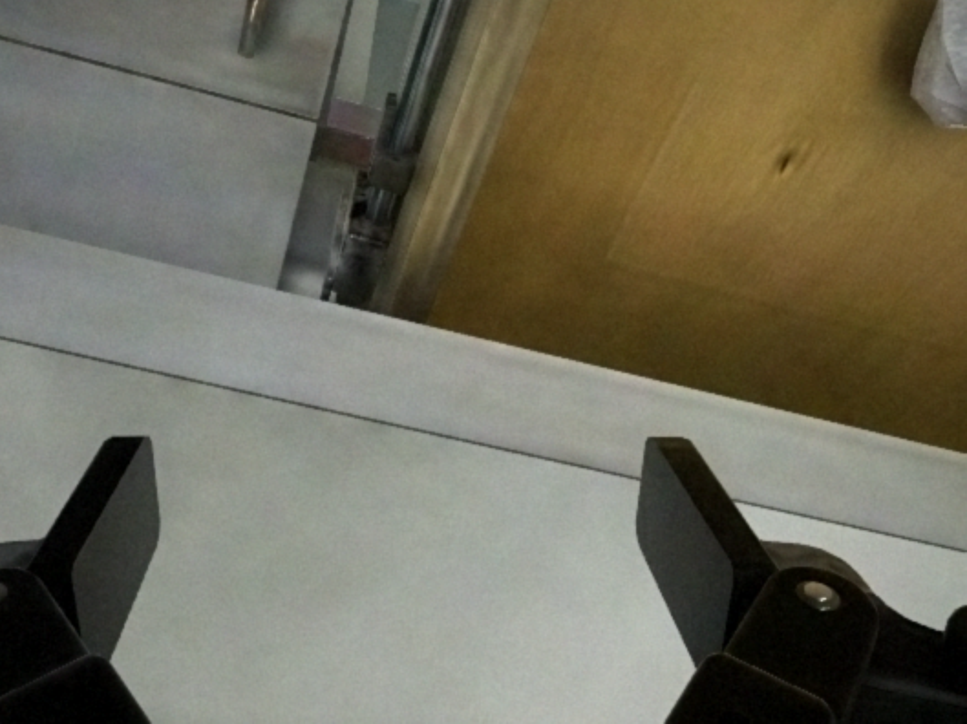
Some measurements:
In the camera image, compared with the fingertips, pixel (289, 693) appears lower.
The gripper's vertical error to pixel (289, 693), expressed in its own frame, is 11.5 cm down.
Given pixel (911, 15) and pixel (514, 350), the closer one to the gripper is pixel (514, 350).
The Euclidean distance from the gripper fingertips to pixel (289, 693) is 13.0 cm.
